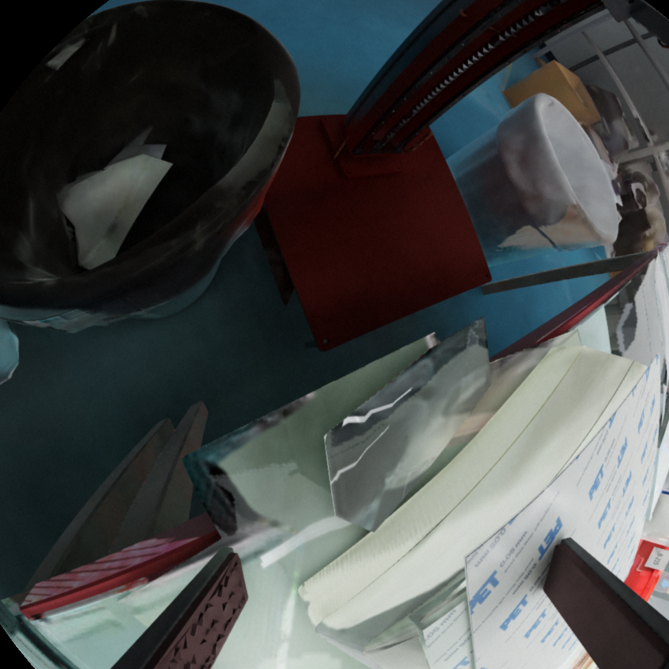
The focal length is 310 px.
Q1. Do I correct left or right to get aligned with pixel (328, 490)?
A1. Left, as far as I can tell.

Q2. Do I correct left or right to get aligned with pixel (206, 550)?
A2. Left, as far as I can tell.

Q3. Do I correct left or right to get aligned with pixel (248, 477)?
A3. Left, as far as I can tell.

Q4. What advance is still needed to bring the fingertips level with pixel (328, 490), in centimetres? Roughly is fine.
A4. About 4 cm.

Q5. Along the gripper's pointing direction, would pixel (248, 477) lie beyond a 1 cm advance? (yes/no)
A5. yes

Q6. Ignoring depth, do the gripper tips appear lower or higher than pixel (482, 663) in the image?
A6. The gripper tips are higher in the image.

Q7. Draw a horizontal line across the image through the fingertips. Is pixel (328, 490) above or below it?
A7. Pixel (328, 490) appears above the fingertips in the image.

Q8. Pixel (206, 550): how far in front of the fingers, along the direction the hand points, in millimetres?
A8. About 15 mm, forward only.

